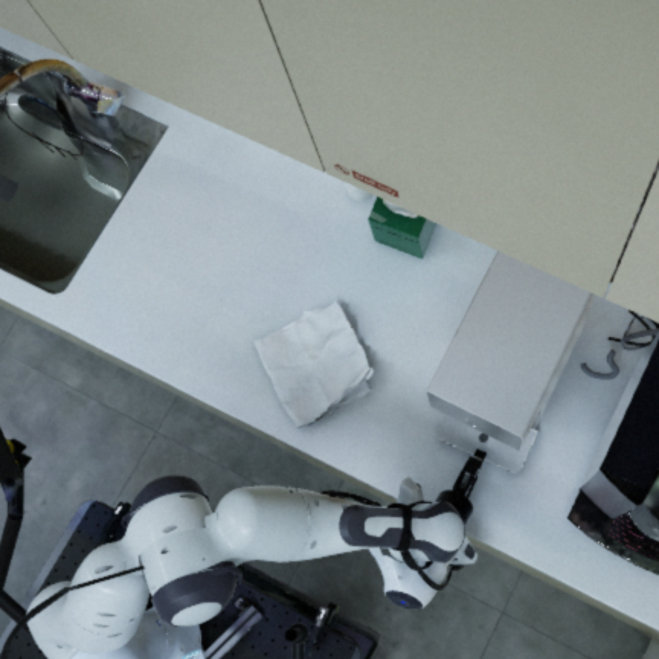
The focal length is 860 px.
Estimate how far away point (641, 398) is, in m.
1.43
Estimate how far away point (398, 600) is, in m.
1.48
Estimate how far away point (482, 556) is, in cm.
252.5
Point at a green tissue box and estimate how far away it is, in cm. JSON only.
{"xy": [414, 238], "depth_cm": 175.3}
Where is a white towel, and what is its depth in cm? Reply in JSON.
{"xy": [318, 359], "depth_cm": 178.4}
